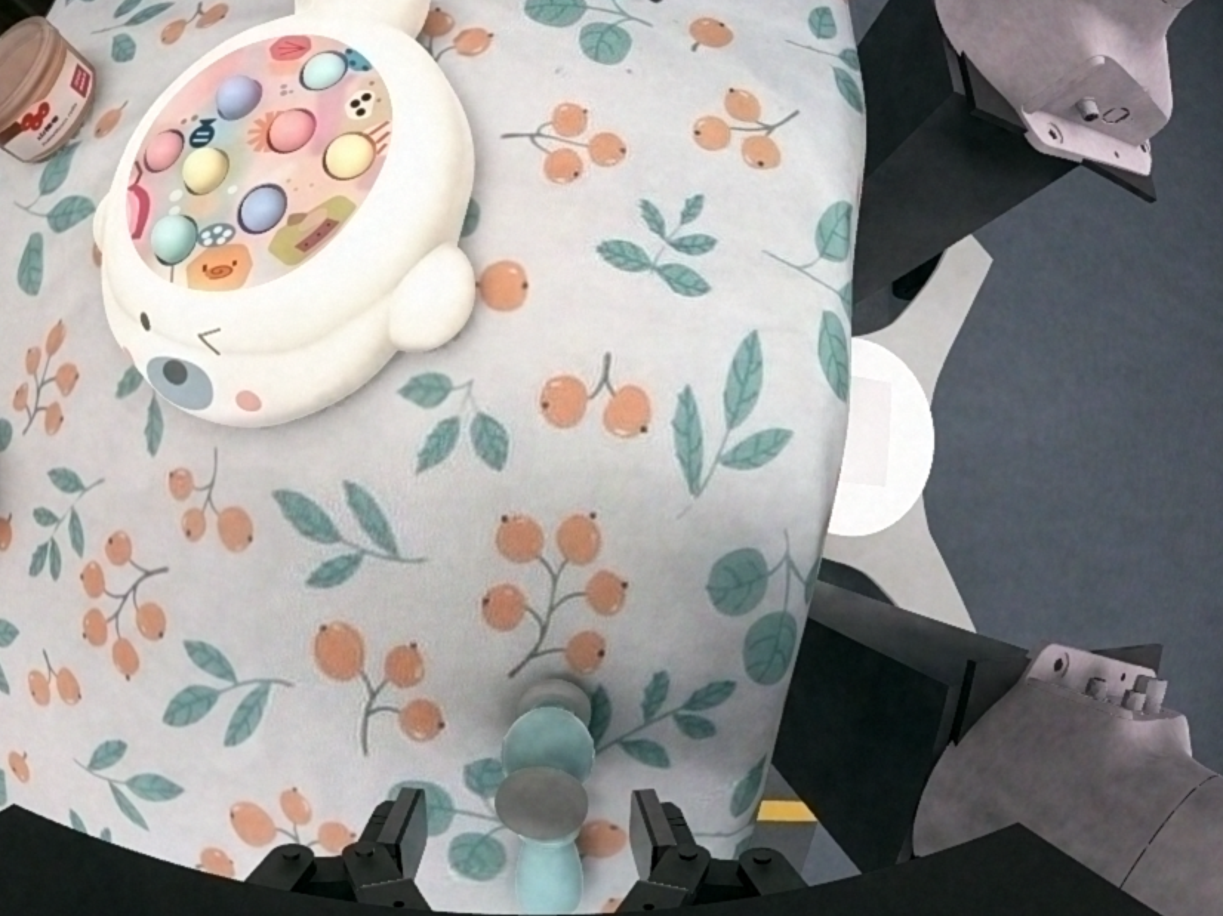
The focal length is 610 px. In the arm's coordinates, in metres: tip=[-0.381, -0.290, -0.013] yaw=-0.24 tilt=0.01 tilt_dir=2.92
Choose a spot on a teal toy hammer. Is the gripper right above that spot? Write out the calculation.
Teal toy hammer: pixel (551, 796)
Going straight down, the gripper lands at: (529, 794)
Error right in the image ~ 0.007 m
Error up in the image ~ 0.000 m
Image right, in the arm's axes = (cos(yaw), sin(yaw)) = (cos(-0.24), sin(-0.24)) = (0.971, -0.238)
Image up, in the arm's axes = (-sin(yaw), cos(yaw)) = (0.238, 0.971)
Move = error right * image right + error up * image up = 0.007 * (0.971, -0.238) + 0.000 * (0.238, 0.971) = (0.007, -0.002) m
New position = tip + move = (-0.381, -0.290) + (0.007, -0.002) = (-0.374, -0.292) m
Length of the move = sqrt(0.007**2 + (-0.002)**2) = 0.007 m
Lined up (within 0.02 m)? 0.007 < 0.02, so yes
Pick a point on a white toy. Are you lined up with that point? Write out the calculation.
White toy: pixel (304, 136)
Going straight down, the gripper lands at: (529, 794)
Error right in the image ~ -0.100 m
Error up in the image ~ 0.258 m
Image right, in the arm's axes = (cos(yaw), sin(yaw)) = (cos(-0.24), sin(-0.24)) = (0.971, -0.238)
Image up, in the arm's axes = (-sin(yaw), cos(yaw)) = (0.238, 0.971)
Move = error right * image right + error up * image up = -0.100 * (0.971, -0.238) + 0.258 * (0.238, 0.971) = (-0.036, 0.274) m
New position = tip + move = (-0.381, -0.290) + (-0.036, 0.274) = (-0.417, -0.016) m
Length of the move = sqrt((-0.036)**2 + 0.274**2) = 0.276 m
Lined up (within 0.02 m)? 0.276 >= 0.02, so no
